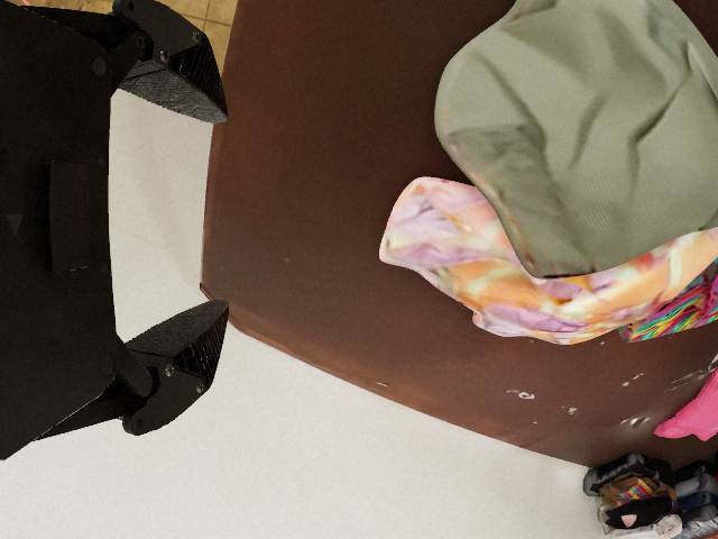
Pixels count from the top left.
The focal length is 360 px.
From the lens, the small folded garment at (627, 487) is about 22.1 inches away.
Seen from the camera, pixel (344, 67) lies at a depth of 12.1 inches.
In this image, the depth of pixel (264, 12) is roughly 11.3 inches.
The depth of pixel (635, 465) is 22.1 inches.
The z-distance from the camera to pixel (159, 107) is 41.6 inches.
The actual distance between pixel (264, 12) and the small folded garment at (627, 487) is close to 42.1 inches.
